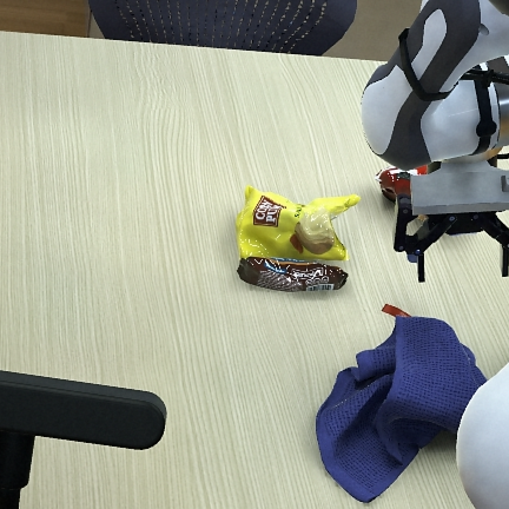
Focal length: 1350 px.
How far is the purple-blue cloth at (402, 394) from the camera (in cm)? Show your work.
Actual span: about 20.9 cm
Edge pixels: (340, 486), (450, 326)
Span in the image = sqrt((450 - 340)^2 + (486 - 326)^2) = 194 px
Distance from the camera = focal length * actual span / span in the image = 1350 * 20.9 / 194 = 145.4 cm
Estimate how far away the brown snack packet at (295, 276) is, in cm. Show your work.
Actual span: about 12.8 cm
Edge pixels: (238, 268), (344, 283)
Span in the image = sqrt((344 - 238)^2 + (283 - 268)^2) = 107 px
Distance from the camera = focal length * actual span / span in the image = 1350 * 12.8 / 107 = 161.5 cm
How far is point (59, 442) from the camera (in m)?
1.308
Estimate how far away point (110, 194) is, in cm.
164.8
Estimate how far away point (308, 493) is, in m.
1.321
